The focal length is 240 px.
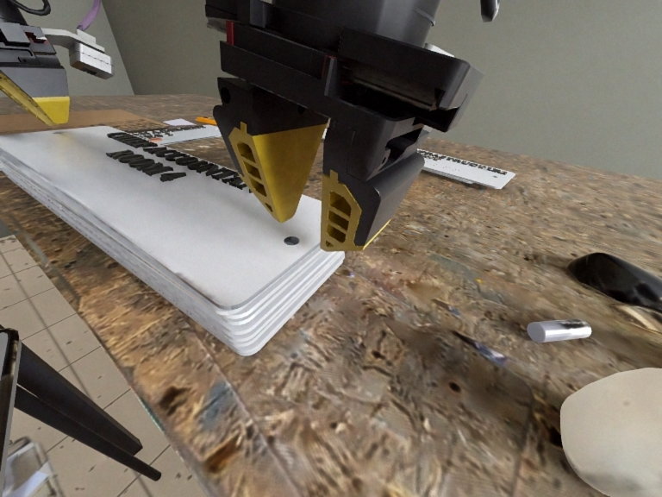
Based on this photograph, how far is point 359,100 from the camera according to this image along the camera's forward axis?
3.38 inches

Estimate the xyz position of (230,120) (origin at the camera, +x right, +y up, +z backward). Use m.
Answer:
(-0.044, 0.056, -0.105)

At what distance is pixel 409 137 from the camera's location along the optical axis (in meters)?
0.103

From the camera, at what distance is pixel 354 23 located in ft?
0.224

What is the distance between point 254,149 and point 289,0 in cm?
5.2

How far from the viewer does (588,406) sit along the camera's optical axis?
12.2 centimetres

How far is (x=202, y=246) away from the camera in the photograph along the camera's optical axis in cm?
15.2

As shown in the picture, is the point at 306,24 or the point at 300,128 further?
the point at 300,128

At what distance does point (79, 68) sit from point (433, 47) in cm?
51.7

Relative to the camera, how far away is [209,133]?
61.3cm

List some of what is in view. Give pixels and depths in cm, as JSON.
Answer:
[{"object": "white sign board", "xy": [434, 162], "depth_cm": 50.2}, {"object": "black scrap", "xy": [639, 286], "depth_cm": 20.8}, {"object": "stool", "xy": [13, 391], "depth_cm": 34.9}]

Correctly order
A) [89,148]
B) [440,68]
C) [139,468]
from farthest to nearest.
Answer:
1. [139,468]
2. [89,148]
3. [440,68]

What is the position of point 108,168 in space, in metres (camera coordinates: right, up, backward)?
(-0.228, 0.082, -0.245)

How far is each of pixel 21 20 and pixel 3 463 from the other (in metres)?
0.539

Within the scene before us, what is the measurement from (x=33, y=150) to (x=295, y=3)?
389mm

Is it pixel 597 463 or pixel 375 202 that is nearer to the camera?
pixel 375 202

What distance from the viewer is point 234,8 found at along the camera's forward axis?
0.082m

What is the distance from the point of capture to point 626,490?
0.330 feet
